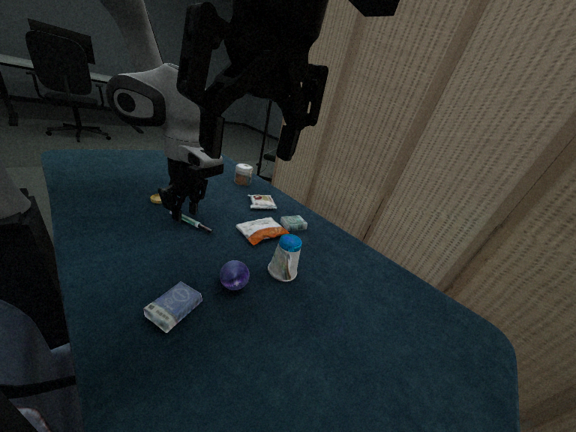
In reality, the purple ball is 0.057 m wide.
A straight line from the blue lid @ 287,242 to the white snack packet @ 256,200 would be 0.334 m long.
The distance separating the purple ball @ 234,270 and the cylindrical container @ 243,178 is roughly 0.543 m.
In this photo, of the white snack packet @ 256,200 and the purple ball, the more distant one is the white snack packet.
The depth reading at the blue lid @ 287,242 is 0.455 m.
